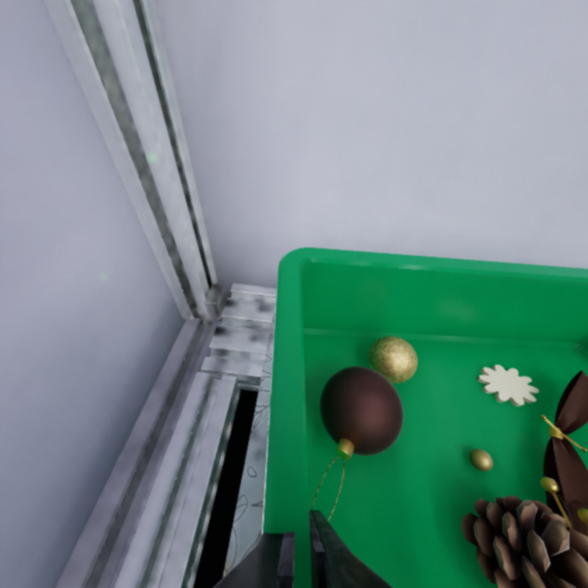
- Checking: how far is the gold ball ornament seen at column 402, row 360 from my camera right now? Use a full sentence.
- Looking through the camera, the gold ball ornament seen at column 402, row 360 is about 13.7 cm away.
- farther from camera: the gold bead seen at column 476, row 455 than the brown ball ornament seen at column 363, row 412?
- yes
- What is the true 3D distance from the point at column 261, row 396 to the gold bead seen at column 476, row 455? Use a full sentence.
- The segment joining the point at column 261, row 396 and the gold bead seen at column 476, row 455 has a length of 11.6 cm.
- dist the gold ball ornament seen at column 402, row 360 to the brown ball ornament seen at column 363, row 412? Use a full sentence.
- The distance separating the gold ball ornament seen at column 402, row 360 and the brown ball ornament seen at column 363, row 412 is roughly 4.6 cm.
- Estimate the distance that separates the point at column 494, row 328 and the point at column 91, row 447. Use a full sentence.
- The estimated distance from the point at column 91, row 447 to the point at column 494, row 328 is 26.9 cm.
